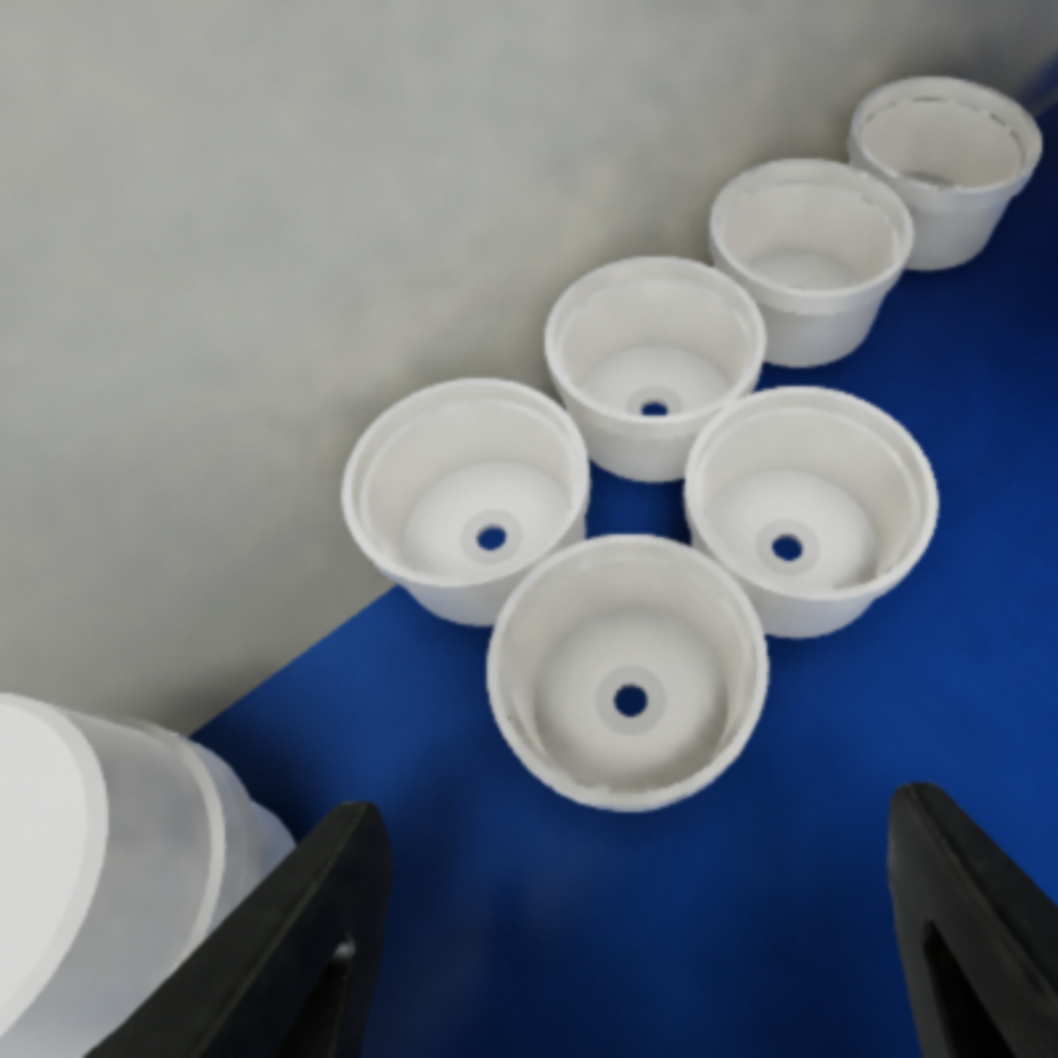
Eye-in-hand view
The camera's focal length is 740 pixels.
(1) Would you mind estimating how wide the white cup @ column 604, row 601 is?
Solution: 5.0cm
